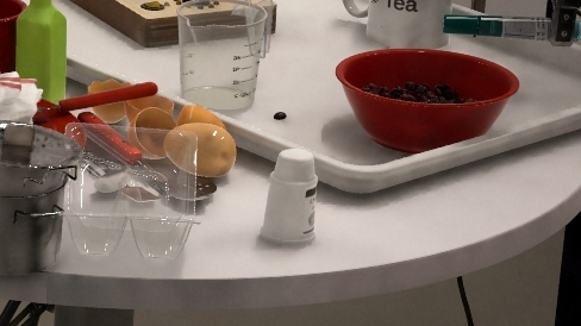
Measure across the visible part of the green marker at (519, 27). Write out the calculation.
Real size: about 6.6 cm
Opposite edges: (478, 25), (549, 29)
Apparent size = sqrt((549 - 478)^2 + (29 - 25)^2) = 71 px
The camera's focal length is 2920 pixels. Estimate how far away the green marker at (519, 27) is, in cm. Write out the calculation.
Distance = focal length * real size / apparent size = 2920 * 6.6 / 71 = 271.4 cm
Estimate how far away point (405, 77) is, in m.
2.680
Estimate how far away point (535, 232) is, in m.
2.463
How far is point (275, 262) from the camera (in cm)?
233.5
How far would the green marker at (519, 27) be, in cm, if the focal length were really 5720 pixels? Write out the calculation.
Distance = focal length * real size / apparent size = 5720 * 6.6 / 71 = 531.7 cm
